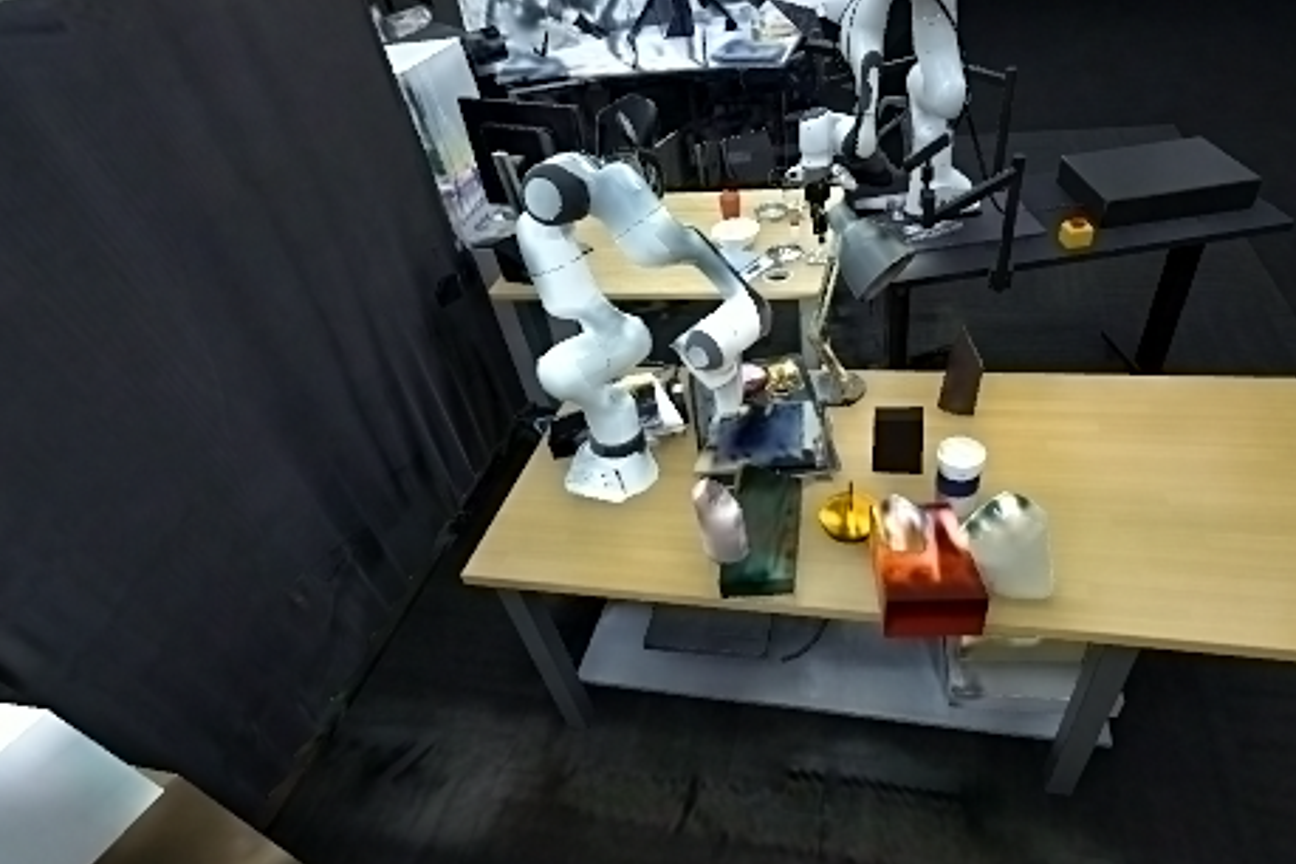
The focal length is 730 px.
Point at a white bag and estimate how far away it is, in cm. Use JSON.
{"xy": [1003, 535], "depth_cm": 127.0}
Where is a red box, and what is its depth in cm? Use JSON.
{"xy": [927, 568], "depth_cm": 130.7}
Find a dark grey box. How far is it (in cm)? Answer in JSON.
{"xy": [1147, 173], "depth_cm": 223.0}
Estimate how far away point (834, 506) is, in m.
1.542
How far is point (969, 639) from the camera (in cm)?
180.5
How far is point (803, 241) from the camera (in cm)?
236.1
